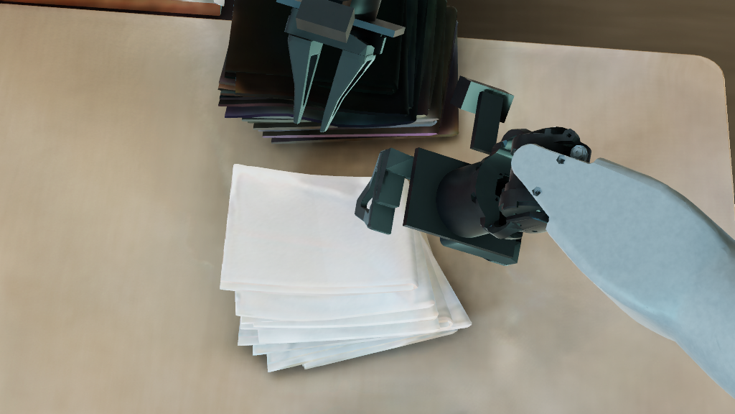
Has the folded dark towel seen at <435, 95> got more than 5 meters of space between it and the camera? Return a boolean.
False
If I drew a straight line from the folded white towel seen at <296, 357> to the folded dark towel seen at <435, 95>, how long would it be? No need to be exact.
0.3 meters
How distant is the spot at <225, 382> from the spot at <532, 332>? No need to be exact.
0.3 meters
